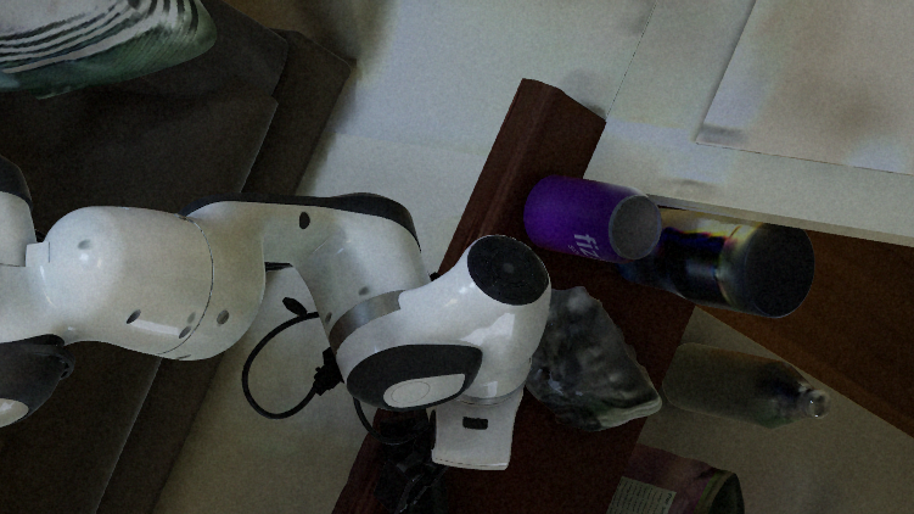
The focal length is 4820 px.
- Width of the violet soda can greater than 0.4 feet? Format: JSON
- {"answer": false}
